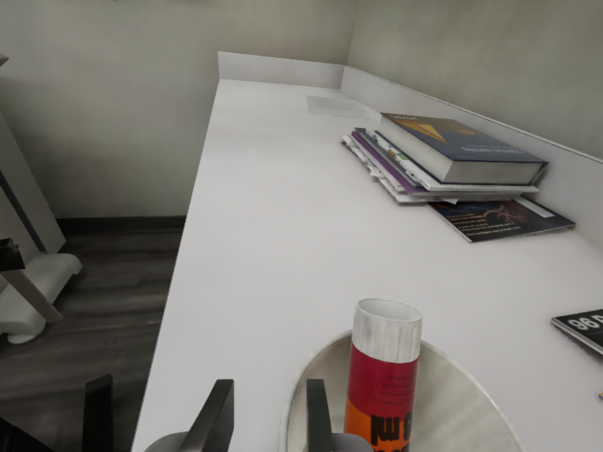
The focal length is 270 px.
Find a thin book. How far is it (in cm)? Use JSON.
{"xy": [407, 165], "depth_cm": 45.9}
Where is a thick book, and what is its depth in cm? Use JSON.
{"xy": [447, 160], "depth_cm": 40.5}
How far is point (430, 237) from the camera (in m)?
0.366
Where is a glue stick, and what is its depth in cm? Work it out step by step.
Location: (387, 353)
Edge pixels: (348, 372), (417, 378)
Size in pixels = √((417 − 348)² + (378 − 372)²) = 69 px
True size ≈ 2.8 cm
Distance = focal length × true size ÷ size in pixels = 270 × 2.8 ÷ 69 = 11.0 cm
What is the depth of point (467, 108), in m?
0.629
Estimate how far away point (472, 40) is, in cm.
61.0
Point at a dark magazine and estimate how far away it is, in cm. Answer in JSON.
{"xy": [480, 213], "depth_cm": 42.4}
